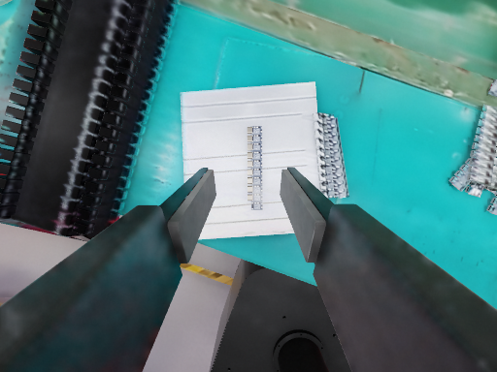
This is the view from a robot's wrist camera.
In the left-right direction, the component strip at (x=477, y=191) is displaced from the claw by 31cm right.
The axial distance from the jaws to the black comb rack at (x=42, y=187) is 7cm.
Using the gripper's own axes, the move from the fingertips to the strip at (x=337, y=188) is 12cm right, 5cm down and 9cm forward.
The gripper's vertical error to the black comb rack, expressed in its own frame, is 4cm down.
